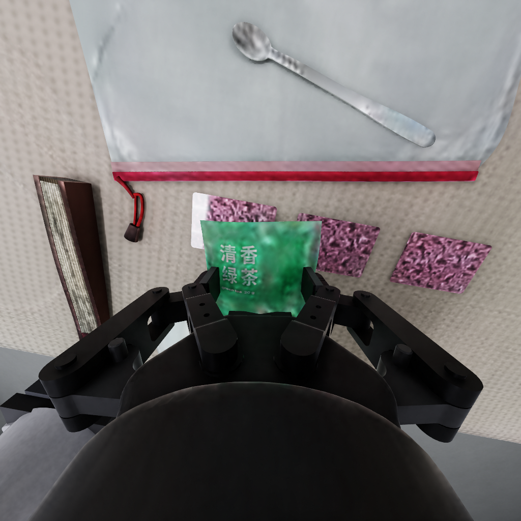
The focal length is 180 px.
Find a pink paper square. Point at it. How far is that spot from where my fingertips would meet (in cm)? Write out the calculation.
Where the fingertips would meet: at (261, 277), depth ≈ 15.4 cm
Pink paper square: at (414, 268), depth ≈ 19.7 cm
Forward = object depth - fingertip depth = 19.7 - 15.4 = 4.3 cm
Right of the fingertips ≈ 16.9 cm
Down from the fingertips ≈ -0.5 cm
Total distance = sqrt(forward^2 + right^2 + down^2) = sqrt(4.3^2 + 16.9^2 + (-0.5)^2) = 17.4 cm
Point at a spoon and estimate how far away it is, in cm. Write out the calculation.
Location: (252, 48)
Edge pixels: (232, 30), (428, 147)
Size in pixels = sqrt((428 - 232)^2 + (147 - 30)^2) = 228 px
Actual size ≈ 18.3 cm
Depth = focal length * actual size / size in pixels = 180 * 18.3 / 228 = 14.4 cm
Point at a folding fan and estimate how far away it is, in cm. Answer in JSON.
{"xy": [72, 232], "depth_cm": 17.6}
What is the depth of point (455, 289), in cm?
20.4
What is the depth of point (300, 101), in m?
0.15
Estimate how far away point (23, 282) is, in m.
0.23
